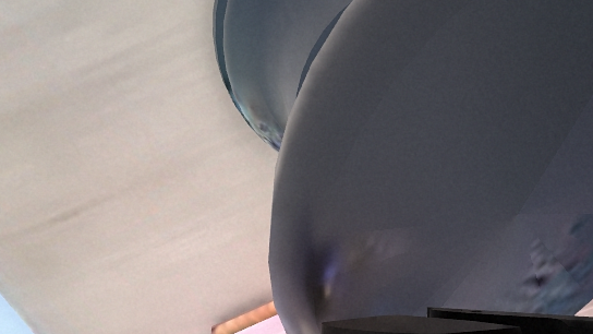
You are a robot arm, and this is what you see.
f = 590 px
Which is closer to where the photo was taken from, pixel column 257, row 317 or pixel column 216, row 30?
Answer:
pixel column 216, row 30
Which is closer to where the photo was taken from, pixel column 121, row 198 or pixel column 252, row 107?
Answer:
pixel column 252, row 107
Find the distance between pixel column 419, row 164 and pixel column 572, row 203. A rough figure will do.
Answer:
about 0.03 m
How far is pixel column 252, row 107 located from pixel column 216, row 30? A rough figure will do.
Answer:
about 0.03 m
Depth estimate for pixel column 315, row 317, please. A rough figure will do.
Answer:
about 0.11 m
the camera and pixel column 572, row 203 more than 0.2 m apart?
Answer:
no
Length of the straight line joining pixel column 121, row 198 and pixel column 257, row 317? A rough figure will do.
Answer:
about 0.08 m
